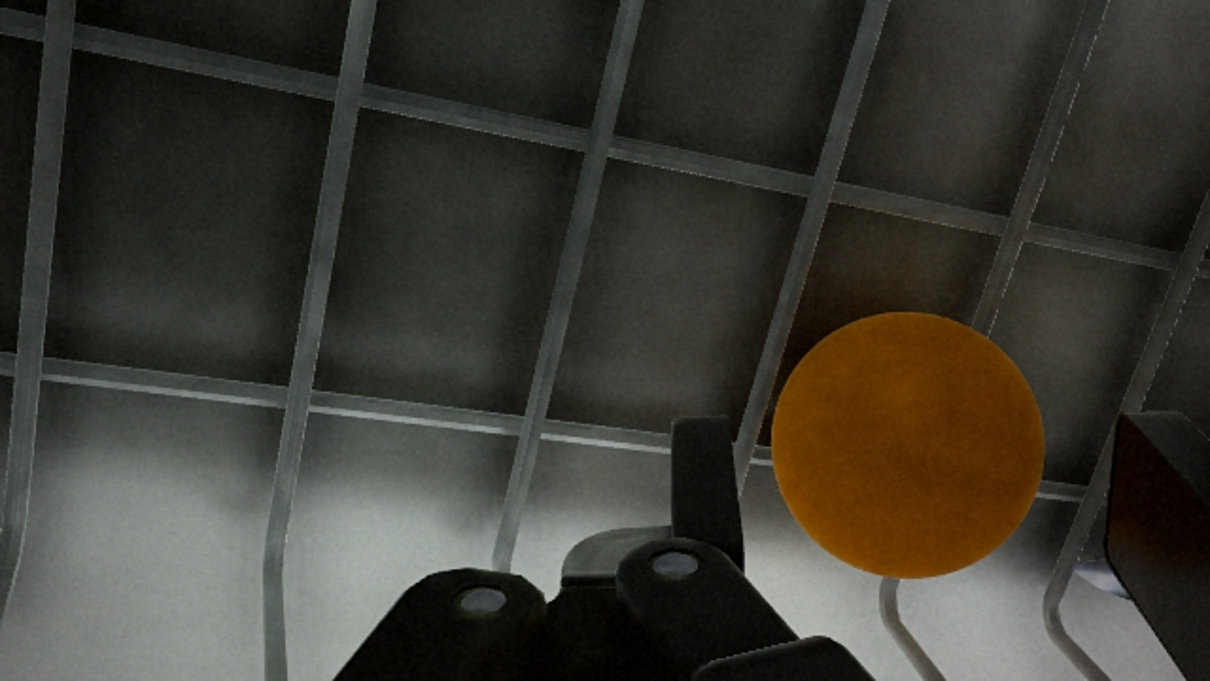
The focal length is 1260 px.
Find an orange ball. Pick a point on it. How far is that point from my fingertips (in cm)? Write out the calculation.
Where the fingertips would meet: pixel (913, 477), depth ≈ 17.0 cm
Orange ball: pixel (914, 485), depth ≈ 17.1 cm
Ahead = object depth - fingertip depth = 17.1 - 17.0 = 0.1 cm
Right of the fingertips ≈ 0.0 cm
Down from the fingertips ≈ 0.1 cm
Straight-line distance = sqrt(ahead^2 + right^2 + down^2) = sqrt(0.1^2 + 0.0^2 + 0.1^2) = 0.1 cm
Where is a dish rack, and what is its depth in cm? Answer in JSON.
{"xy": [33, 303], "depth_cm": 16.2}
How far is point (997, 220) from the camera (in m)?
0.200
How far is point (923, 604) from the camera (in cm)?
23.1
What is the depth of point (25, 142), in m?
0.161
